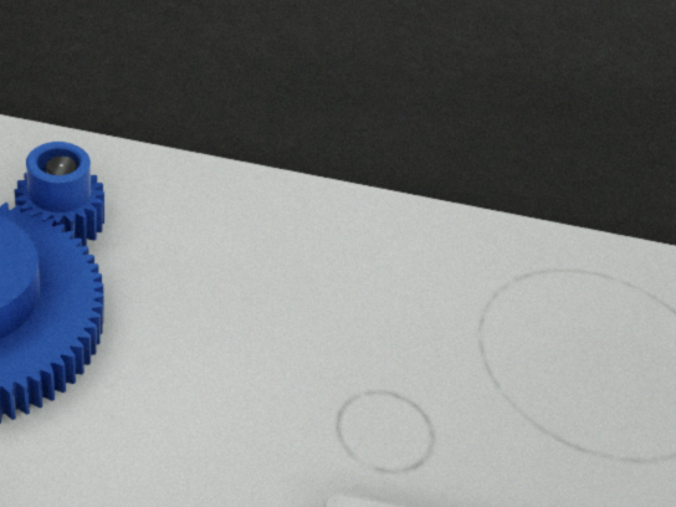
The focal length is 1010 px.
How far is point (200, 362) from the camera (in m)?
0.24
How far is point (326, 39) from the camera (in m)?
0.35
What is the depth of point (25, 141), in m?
0.28
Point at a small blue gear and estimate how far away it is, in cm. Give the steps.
Position in the image: (39, 188)
Edge pixels: (26, 165), (104, 209)
Span in pixels = sqrt((104 - 26)^2 + (209 - 165)^2) = 90 px
True span ≈ 2.3 cm
Distance from the camera = focal length * true span / span in pixels = 1010 * 2.3 / 90 = 25.8 cm
